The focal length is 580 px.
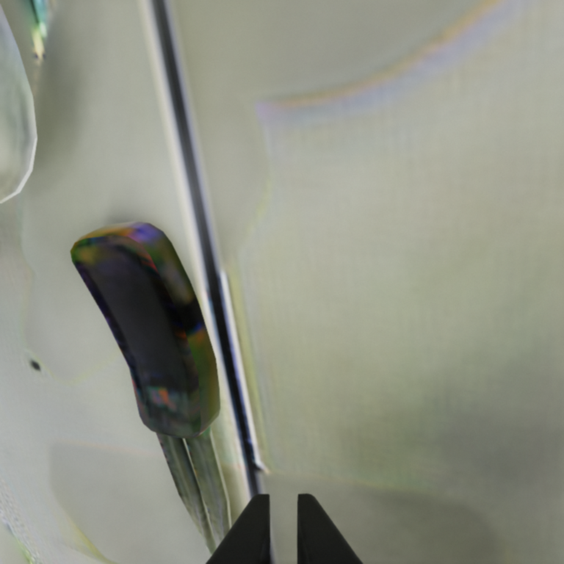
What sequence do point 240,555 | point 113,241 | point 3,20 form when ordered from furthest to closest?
1. point 113,241
2. point 3,20
3. point 240,555

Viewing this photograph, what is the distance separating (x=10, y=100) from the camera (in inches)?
4.82

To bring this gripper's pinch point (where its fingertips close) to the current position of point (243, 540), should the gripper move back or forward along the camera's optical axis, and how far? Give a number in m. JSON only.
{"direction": "back", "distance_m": 0.028}

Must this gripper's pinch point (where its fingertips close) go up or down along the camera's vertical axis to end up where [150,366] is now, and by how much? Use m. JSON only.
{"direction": "up", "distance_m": 0.026}

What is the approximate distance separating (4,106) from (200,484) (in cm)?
11.1

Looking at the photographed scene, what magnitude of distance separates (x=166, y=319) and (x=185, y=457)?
0.048m

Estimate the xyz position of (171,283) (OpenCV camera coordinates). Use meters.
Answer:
(-0.027, 0.000, 0.138)

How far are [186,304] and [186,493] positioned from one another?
6.5 centimetres

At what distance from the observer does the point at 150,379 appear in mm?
154

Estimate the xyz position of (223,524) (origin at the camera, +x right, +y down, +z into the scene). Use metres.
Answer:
(-0.017, 0.071, 0.169)

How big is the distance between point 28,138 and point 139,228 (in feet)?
0.102

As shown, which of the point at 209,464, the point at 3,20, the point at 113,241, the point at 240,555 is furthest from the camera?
the point at 209,464

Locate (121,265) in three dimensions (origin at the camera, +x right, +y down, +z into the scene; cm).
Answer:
(-3.9, -0.4, 13.9)

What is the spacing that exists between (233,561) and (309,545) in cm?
1.2

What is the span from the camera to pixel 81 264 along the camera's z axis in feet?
0.471

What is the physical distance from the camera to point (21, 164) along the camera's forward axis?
0.443ft

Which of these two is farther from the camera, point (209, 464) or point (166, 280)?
point (209, 464)

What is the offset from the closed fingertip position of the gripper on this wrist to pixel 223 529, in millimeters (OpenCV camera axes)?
(-18, 24, 53)

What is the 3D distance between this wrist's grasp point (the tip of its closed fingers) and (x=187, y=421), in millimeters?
45

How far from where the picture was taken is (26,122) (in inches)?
4.99

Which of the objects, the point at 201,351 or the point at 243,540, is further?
the point at 201,351

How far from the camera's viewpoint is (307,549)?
87mm

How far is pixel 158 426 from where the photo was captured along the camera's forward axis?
15.9 cm

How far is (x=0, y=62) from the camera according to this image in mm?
117

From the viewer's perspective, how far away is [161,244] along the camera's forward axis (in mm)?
137

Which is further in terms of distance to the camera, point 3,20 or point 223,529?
point 223,529

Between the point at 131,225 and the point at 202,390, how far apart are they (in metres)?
0.045
